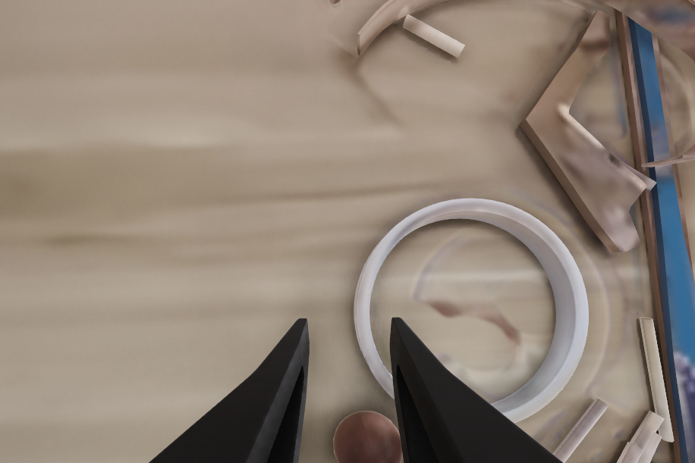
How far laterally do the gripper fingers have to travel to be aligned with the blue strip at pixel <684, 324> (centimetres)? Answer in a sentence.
Laterally, the blue strip at pixel <684, 324> lies away from the gripper tips by 13.7 cm to the right.

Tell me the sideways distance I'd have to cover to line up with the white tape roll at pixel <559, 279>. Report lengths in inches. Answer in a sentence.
In the left-right direction, the white tape roll at pixel <559, 279> is displaced from the claw by 3.4 in to the right.

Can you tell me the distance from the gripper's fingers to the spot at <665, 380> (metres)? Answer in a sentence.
From the fingertips, the distance to the spot at <665, 380> comes to 0.139 m.

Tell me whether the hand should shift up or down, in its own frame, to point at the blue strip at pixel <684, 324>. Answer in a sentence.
To aim directly at the blue strip at pixel <684, 324>, the end effector must shift, in its own frame, down.

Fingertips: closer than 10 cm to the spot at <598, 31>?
nope

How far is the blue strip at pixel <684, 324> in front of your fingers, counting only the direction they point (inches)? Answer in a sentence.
In the gripper's forward direction, the gap from the tips to the blue strip at pixel <684, 324> measures 0.6 in.

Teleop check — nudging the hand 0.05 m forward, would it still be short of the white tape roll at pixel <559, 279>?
nope

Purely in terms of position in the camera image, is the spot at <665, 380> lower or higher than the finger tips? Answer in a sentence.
In the camera image, the spot at <665, 380> appears lower than the finger tips.

